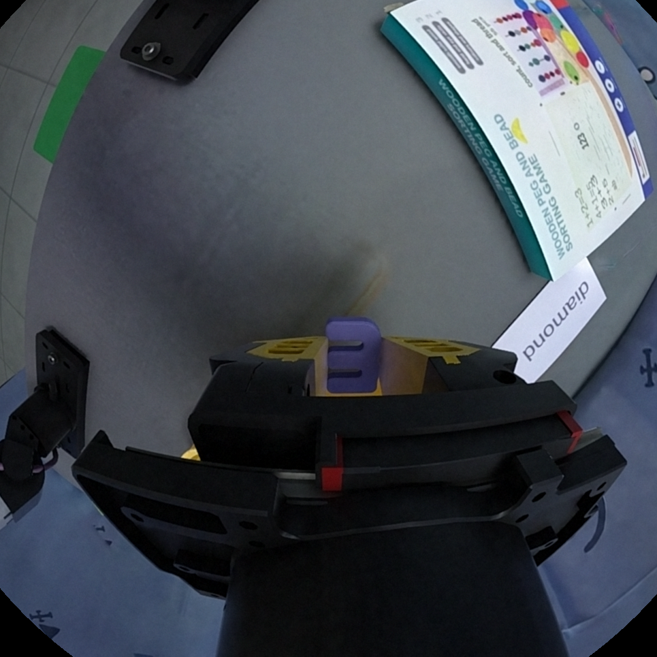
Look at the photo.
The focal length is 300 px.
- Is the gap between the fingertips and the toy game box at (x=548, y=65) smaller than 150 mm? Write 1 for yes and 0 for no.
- 0
